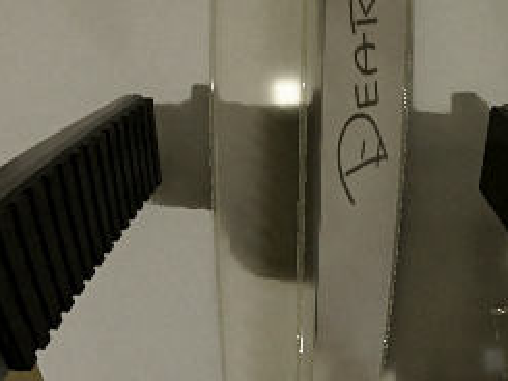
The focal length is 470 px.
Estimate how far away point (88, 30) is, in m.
0.137
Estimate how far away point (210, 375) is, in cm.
17.7
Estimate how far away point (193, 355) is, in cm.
17.4
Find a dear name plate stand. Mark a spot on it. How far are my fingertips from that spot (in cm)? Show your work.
Where the fingertips would meet: at (321, 124), depth ≈ 11.0 cm
Dear name plate stand: at (332, 226), depth ≈ 11.5 cm
Ahead = object depth - fingertip depth = 11.5 - 11.0 = 0.5 cm
Right of the fingertips ≈ 0.3 cm
Down from the fingertips ≈ 2.4 cm
Straight-line distance = √(ahead² + right² + down²) = √(0.5² + 0.3² + 2.4²) = 2.5 cm
